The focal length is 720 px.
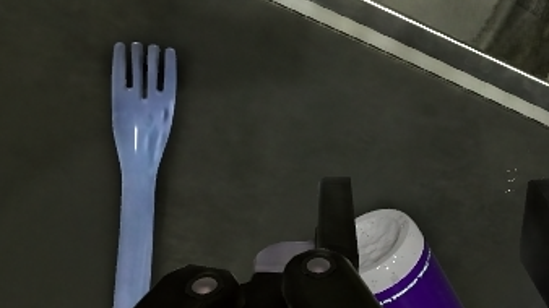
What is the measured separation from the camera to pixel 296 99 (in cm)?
32.3

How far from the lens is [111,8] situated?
11.89 inches

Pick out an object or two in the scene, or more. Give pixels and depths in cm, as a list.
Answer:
- blue plastic fork (134,128): 32.2 cm

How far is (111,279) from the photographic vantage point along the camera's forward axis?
1.176 feet

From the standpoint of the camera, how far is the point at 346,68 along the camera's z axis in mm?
318

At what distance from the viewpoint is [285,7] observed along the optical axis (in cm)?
30.6

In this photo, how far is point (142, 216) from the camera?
0.338 metres

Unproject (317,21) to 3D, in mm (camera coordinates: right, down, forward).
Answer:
(19, -57, 309)

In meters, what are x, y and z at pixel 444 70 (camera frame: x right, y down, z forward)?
(0.081, -0.040, 0.339)

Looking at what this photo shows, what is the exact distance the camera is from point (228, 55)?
0.313 metres

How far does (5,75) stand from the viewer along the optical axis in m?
0.312
